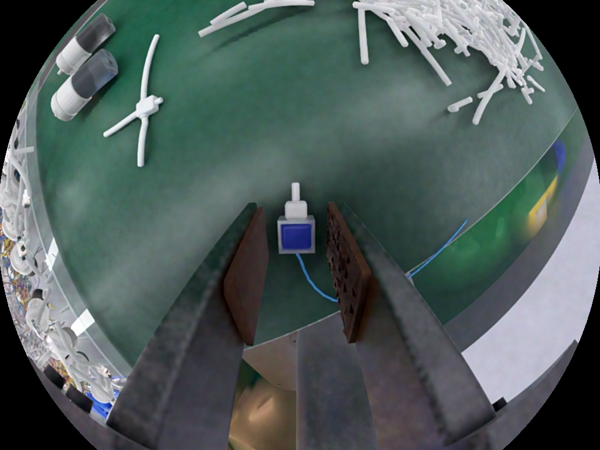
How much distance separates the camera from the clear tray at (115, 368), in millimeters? Approx. 101 mm.
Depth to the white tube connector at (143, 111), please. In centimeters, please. Approx. 7.7 cm.
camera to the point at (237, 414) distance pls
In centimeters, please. Approx. 41.5 cm.
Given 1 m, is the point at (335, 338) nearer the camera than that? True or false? True.
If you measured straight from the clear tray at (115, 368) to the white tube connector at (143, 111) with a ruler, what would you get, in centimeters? Approx. 20.8 cm.
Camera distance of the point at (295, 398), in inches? Approx. 28.2 in.
